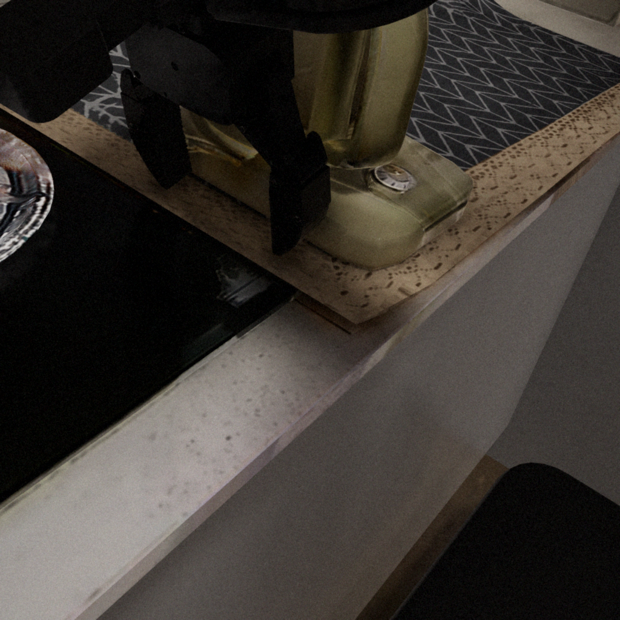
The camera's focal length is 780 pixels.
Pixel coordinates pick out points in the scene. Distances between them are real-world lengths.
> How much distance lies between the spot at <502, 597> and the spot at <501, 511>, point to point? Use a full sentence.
The spot at <501, 511> lies at a distance from the spot at <502, 597> of about 122 millimeters.
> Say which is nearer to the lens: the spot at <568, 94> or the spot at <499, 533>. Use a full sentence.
Of the spot at <568, 94> and the spot at <499, 533>, the lower depth value goes to the spot at <568, 94>.
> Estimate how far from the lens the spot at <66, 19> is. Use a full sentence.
Relative to the camera, the spot at <66, 19> sits at a depth of 338 millimeters.
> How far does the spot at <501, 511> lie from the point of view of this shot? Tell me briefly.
The spot at <501, 511> sits 993 millimeters from the camera.
